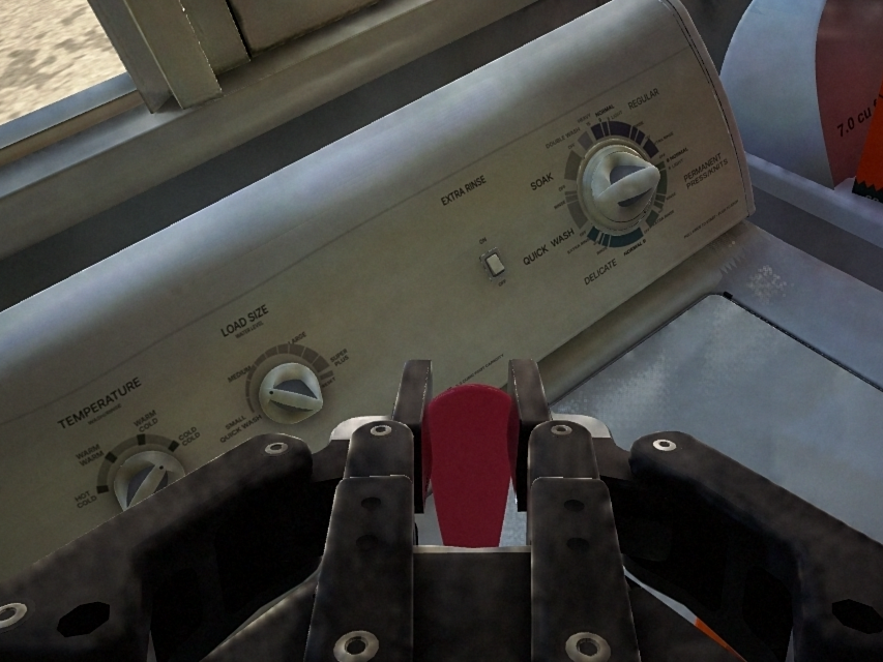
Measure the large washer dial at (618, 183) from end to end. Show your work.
True span ≈ 6.2 cm
Endpoints: (599, 223), (635, 151)
Span in the image = sqrt((635 - 599)^2 + (223 - 151)^2) = 80 px
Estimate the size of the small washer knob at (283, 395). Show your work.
True span ≈ 3.8 cm
Endpoints: (262, 407), (317, 379)
Span in the image = sqrt((317 - 262)^2 + (407 - 379)^2) = 62 px
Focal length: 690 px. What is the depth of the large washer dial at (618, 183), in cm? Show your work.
Distance from the camera = focal length * true span / span in the image = 690 * 6.2 / 80 = 53.5 cm
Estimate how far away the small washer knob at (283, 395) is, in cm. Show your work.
Distance from the camera = focal length * true span / span in the image = 690 * 3.8 / 62 = 42.3 cm
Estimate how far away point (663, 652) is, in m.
0.084
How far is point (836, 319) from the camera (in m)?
0.528
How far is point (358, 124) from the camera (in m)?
0.682
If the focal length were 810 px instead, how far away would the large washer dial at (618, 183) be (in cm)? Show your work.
Distance from the camera = focal length * true span / span in the image = 810 * 6.2 / 80 = 62.8 cm
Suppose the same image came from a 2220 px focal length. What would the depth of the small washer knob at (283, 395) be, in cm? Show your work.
Distance from the camera = focal length * true span / span in the image = 2220 * 3.8 / 62 = 136.1 cm
